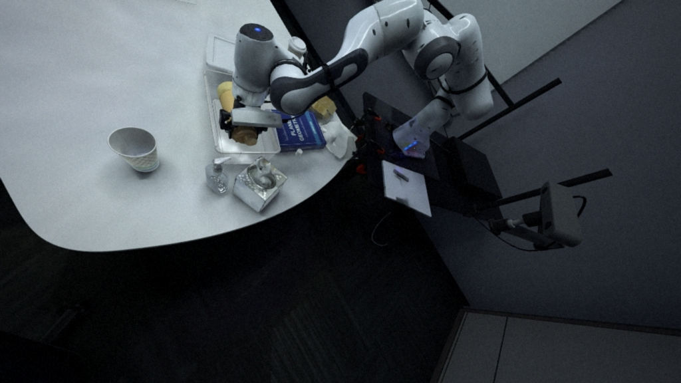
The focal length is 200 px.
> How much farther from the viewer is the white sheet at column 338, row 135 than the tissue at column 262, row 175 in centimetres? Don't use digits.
Forty-eight centimetres
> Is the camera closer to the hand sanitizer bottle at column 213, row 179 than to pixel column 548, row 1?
Yes
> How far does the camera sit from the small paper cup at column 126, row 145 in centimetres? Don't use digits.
Fifty-three centimetres
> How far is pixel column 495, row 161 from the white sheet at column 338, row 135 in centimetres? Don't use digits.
One hundred twenty-five centimetres
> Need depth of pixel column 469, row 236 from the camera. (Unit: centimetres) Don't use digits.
One hundred eighty centimetres
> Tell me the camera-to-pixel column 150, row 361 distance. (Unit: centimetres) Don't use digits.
Ninety-one centimetres
